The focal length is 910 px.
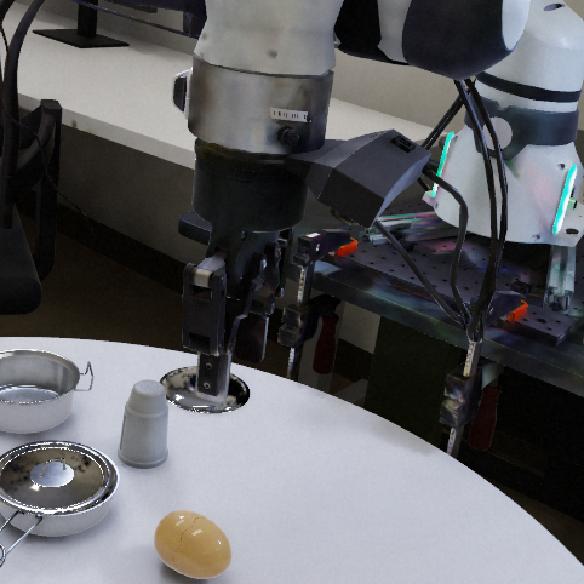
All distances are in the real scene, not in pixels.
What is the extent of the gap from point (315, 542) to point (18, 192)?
1146 millimetres

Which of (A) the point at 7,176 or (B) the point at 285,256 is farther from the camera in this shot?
(A) the point at 7,176

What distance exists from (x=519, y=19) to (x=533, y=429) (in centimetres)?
104.4

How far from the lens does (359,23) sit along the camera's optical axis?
57.2 cm

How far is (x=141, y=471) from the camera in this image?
801 mm

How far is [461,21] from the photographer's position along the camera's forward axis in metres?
0.537

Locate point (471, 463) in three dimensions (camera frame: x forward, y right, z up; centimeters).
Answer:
(216.6, 42.4, -40.3)

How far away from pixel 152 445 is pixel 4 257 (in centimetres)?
104.8

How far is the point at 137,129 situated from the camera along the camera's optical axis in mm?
1823

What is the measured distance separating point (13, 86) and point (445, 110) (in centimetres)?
104.6

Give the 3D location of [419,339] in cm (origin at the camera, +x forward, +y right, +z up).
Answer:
(101.6, 14.2, -5.3)

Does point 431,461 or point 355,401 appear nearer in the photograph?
point 431,461

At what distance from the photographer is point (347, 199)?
51.3cm

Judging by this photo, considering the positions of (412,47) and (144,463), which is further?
(144,463)

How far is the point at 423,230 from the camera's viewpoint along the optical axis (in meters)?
1.098

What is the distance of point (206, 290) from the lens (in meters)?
0.566

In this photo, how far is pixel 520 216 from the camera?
98.1 cm
